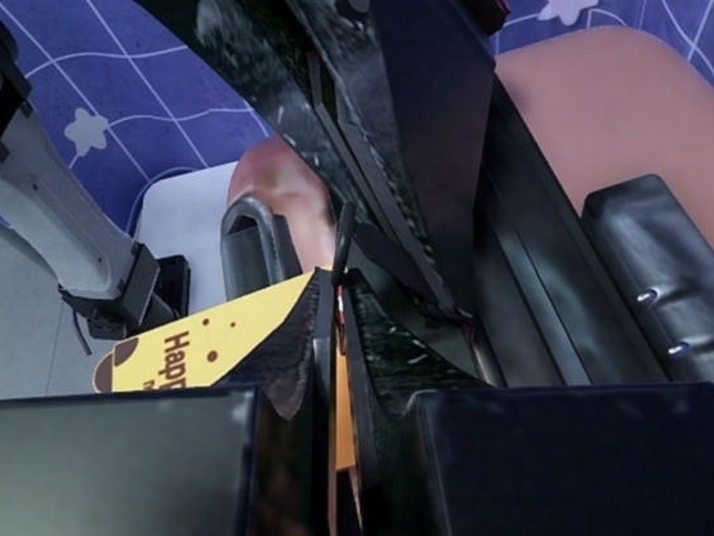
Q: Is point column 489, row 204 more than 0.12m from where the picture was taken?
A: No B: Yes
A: B: Yes
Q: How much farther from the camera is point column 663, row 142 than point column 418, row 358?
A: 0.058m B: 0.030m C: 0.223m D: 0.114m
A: D: 0.114m
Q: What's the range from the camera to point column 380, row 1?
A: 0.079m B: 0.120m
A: B: 0.120m
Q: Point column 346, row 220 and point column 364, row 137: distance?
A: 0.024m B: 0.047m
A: A: 0.024m
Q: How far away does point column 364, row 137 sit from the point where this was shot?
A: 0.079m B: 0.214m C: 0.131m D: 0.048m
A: C: 0.131m
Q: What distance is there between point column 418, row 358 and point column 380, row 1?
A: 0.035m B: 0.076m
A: B: 0.076m
